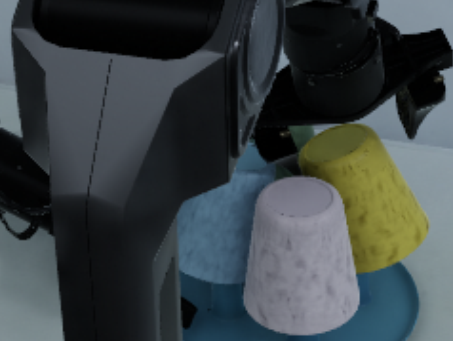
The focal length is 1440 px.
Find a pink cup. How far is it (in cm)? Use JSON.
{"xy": [276, 294], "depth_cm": 95.5}
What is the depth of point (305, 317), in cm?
95.6
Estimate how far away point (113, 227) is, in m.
0.546
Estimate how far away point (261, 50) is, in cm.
56.5
